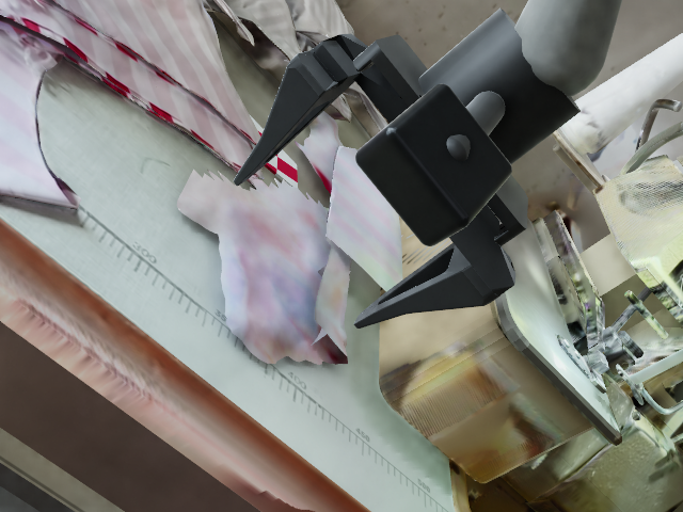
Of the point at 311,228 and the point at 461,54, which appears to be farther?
the point at 311,228

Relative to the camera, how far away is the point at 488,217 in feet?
1.057

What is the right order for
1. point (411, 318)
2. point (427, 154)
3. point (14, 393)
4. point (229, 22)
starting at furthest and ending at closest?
1. point (14, 393)
2. point (229, 22)
3. point (411, 318)
4. point (427, 154)

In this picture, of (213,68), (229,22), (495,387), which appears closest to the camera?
(495,387)

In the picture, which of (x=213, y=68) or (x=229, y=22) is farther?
(x=229, y=22)

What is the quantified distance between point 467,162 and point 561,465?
0.982ft

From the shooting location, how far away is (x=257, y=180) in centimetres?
47.3

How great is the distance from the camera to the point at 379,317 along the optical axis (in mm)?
369

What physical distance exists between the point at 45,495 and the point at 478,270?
2.991 feet

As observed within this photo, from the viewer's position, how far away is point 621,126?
2.282ft

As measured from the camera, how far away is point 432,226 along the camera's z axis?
25.2 cm

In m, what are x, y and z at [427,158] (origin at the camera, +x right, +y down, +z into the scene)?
(0.028, -0.032, 0.245)

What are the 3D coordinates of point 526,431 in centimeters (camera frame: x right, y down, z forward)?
(10.8, 10.3, 44.3)

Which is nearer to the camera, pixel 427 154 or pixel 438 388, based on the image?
pixel 427 154

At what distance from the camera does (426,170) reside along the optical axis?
24.4 centimetres

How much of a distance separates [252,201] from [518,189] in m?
0.155

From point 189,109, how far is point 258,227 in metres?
0.093

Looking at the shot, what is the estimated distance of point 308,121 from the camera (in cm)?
37.4

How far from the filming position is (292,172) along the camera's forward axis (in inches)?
20.87

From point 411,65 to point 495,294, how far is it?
11.0 cm

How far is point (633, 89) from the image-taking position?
680 millimetres

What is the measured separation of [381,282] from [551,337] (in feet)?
0.360

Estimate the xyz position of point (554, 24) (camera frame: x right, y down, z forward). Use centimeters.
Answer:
(8.2, -8.9, 29.1)
